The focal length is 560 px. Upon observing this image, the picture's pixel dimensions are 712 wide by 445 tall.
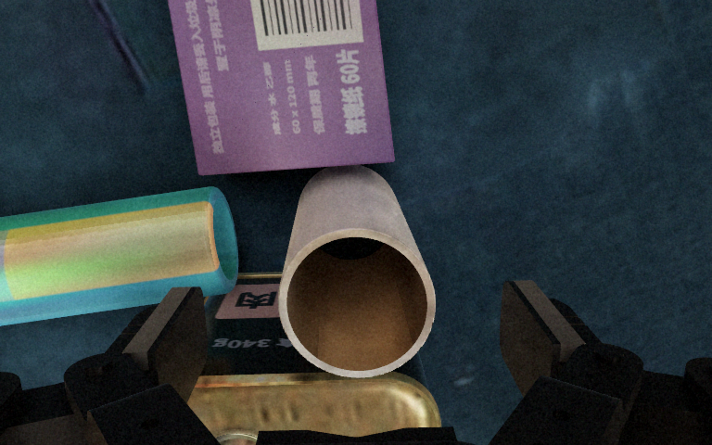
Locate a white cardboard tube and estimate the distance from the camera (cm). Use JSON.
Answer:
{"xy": [371, 309], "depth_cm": 20.7}

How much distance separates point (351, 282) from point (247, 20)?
10.8 cm

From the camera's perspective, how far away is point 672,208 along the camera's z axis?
25.7 cm

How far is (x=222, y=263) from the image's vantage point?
0.24 meters

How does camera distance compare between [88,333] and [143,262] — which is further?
[88,333]

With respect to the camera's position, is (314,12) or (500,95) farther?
(500,95)

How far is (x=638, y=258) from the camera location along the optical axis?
26.3 cm

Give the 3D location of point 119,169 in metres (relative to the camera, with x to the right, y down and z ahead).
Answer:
(-0.103, -0.023, 0.246)

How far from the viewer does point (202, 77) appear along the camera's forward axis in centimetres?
19.8

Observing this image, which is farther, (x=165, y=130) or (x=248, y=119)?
(x=165, y=130)

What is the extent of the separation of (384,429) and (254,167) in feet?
0.33

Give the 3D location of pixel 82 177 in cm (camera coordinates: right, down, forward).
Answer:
(-12.0, -2.0, 24.6)

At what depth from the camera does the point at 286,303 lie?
0.16m

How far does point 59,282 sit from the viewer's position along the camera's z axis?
8.35 inches

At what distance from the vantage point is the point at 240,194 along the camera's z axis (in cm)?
25.0

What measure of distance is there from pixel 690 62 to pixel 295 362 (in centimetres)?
20.5

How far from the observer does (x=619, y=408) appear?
8.6 centimetres

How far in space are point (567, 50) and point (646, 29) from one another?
3.3cm
